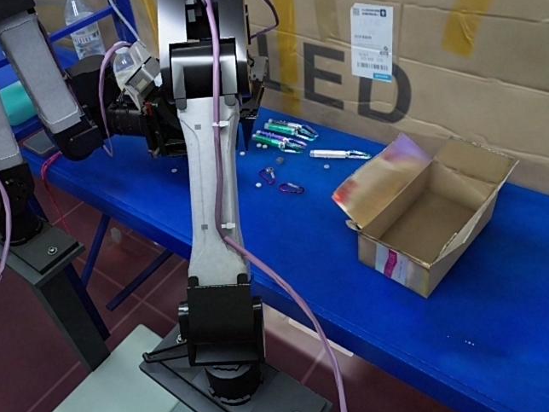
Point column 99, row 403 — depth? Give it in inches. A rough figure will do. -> 38
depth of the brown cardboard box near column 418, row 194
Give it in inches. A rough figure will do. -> 31
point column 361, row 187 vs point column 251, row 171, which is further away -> point column 251, row 171
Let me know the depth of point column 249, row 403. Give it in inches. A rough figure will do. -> 21
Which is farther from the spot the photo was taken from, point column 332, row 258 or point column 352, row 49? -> point column 352, row 49
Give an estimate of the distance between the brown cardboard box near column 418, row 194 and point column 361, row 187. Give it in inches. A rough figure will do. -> 6
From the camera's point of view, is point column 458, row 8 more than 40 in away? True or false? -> false
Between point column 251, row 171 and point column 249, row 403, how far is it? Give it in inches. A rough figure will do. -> 18
